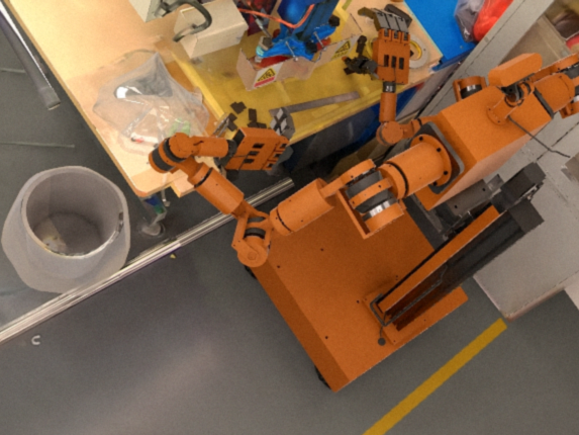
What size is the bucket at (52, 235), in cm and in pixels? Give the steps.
Real size: about 42.1 cm
Opposite edges: (65, 165), (65, 294)
Size in the image = 294 - 165 = 129 px
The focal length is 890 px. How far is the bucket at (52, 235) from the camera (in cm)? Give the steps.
Depth = focal length * real size / size in the image = 890 * 42.1 / 129 = 290.5 cm
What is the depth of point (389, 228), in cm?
323.8
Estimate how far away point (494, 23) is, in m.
3.016
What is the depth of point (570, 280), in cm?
325.8
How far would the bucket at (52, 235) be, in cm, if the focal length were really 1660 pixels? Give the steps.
Depth = focal length * real size / size in the image = 1660 * 42.1 / 129 = 541.8 cm
